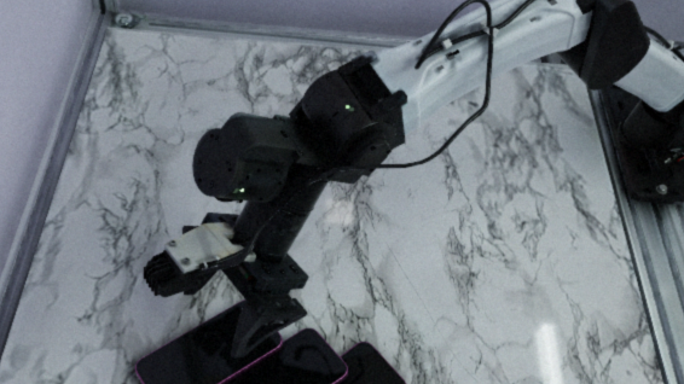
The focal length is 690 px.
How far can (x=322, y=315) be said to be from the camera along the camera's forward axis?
0.765 metres

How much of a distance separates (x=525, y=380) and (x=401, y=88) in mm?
369

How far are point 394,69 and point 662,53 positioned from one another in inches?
13.10

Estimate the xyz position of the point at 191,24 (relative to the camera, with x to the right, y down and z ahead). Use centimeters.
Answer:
(-24.2, -26.8, 107.9)

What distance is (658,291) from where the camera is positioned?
0.854 meters

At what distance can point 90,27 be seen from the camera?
39.28 inches

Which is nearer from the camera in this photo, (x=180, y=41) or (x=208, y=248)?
(x=208, y=248)

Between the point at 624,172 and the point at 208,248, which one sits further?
the point at 624,172

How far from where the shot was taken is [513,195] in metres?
0.898

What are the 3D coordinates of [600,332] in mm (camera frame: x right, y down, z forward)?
(283, 156, 800)

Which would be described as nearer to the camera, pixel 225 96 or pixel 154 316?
pixel 154 316

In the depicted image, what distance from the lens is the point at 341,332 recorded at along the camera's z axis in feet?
2.481

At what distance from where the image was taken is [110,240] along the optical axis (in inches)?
30.79

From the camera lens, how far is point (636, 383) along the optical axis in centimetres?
77.0

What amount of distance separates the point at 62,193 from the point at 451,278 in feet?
1.568

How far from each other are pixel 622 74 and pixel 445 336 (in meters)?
0.322

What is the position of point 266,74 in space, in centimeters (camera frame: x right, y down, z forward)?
(-10.9, -16.8, 97.1)

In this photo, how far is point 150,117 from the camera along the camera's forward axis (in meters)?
0.898

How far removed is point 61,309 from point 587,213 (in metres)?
0.643

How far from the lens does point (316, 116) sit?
22.93 inches

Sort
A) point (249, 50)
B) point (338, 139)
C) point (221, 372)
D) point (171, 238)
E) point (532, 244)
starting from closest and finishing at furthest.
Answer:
point (338, 139) → point (221, 372) → point (171, 238) → point (532, 244) → point (249, 50)

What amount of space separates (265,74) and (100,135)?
24.7 cm

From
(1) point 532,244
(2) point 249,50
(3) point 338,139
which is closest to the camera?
(3) point 338,139
